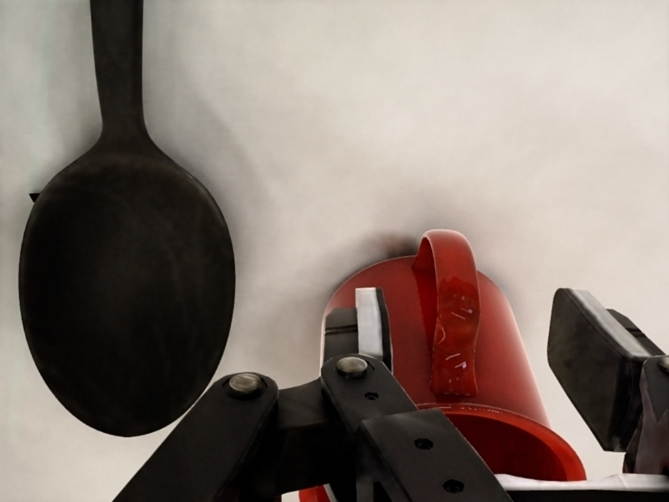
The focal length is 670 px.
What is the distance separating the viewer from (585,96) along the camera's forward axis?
220mm

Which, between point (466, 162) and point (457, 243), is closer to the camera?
point (457, 243)

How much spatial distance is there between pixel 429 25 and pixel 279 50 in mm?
47

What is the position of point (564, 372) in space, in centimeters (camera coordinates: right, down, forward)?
(5.3, 2.8, 15.5)

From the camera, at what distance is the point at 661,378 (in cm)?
11.9

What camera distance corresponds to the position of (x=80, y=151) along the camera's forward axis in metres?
0.235

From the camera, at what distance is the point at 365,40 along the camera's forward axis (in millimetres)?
210

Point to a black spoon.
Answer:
(134,322)

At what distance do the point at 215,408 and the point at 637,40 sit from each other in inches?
6.96

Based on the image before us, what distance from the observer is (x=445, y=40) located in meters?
0.210

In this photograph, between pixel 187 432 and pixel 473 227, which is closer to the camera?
pixel 187 432

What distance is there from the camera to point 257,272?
10.47 inches

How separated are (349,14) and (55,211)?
0.118 metres

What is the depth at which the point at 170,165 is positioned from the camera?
0.215 meters

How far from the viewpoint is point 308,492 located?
0.216m

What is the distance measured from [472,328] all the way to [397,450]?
0.368ft

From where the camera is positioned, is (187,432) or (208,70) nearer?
(187,432)

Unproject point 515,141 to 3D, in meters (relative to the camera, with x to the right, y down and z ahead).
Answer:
(0.062, -0.038, 0.230)
